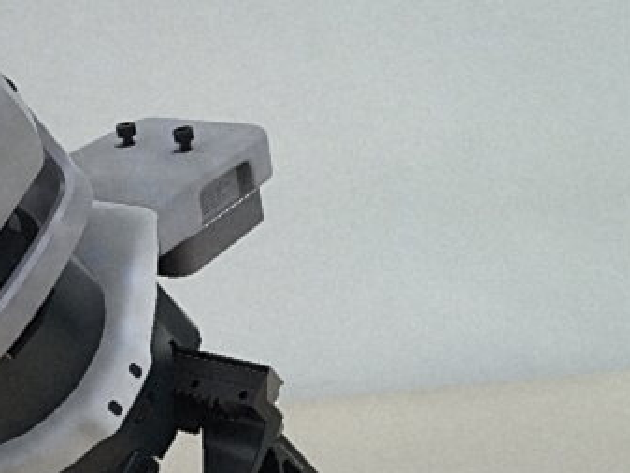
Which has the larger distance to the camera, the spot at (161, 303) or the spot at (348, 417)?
The spot at (348, 417)
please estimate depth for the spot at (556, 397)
About 31.1 inches
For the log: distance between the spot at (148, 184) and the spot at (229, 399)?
About 2.2 inches
